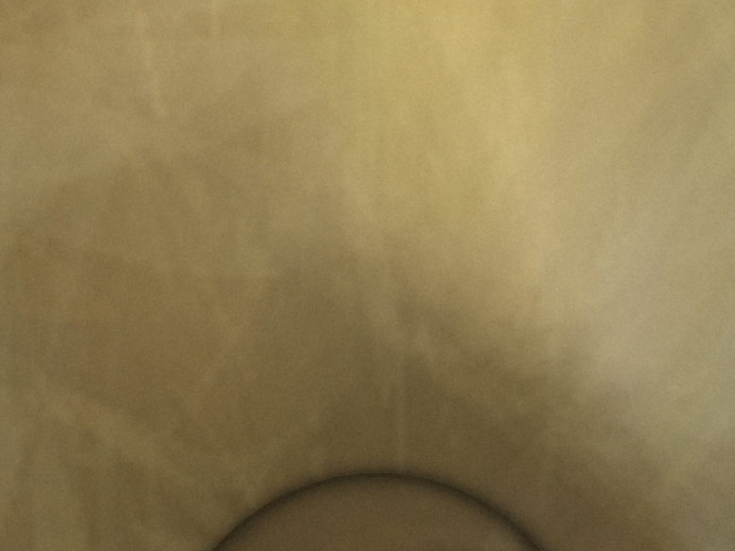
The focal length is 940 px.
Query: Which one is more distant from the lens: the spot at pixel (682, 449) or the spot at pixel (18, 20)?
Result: spot at pixel (682, 449)
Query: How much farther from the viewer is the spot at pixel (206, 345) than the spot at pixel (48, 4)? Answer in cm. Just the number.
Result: 3.7
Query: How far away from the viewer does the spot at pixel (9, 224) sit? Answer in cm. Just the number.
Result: 7.6
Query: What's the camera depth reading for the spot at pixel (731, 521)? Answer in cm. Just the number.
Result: 9.6
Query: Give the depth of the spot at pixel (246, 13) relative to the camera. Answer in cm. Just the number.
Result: 8.4
